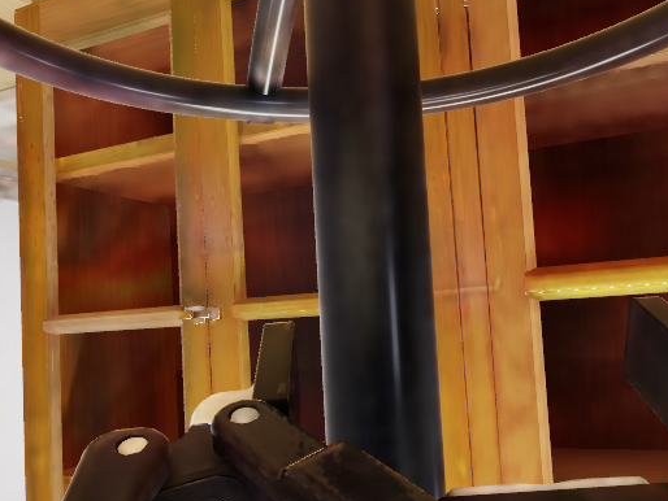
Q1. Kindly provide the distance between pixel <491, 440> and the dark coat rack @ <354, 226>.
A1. 79.3 cm.

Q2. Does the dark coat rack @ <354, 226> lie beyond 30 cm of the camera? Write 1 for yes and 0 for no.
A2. 0

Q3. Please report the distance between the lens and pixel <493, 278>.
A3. 93.9 cm.

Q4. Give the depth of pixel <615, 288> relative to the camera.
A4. 86.9 cm.

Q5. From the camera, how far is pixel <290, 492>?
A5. 9.6 cm.

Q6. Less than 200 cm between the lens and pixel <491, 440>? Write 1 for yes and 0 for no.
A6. 1

